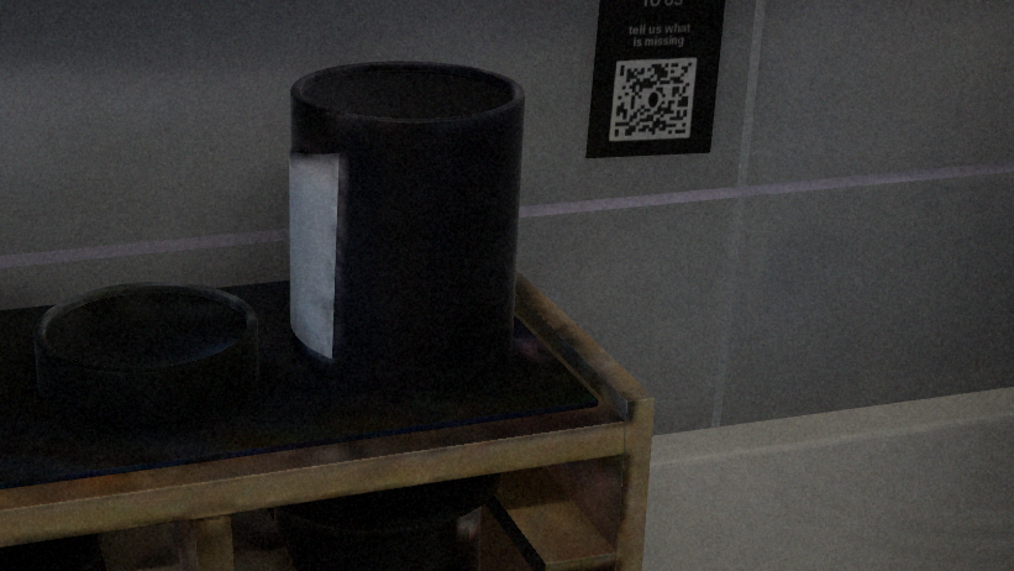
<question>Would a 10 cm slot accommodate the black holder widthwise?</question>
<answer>Yes.</answer>
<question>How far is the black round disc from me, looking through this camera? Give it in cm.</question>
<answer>The depth of the black round disc is 43.2 cm.</answer>
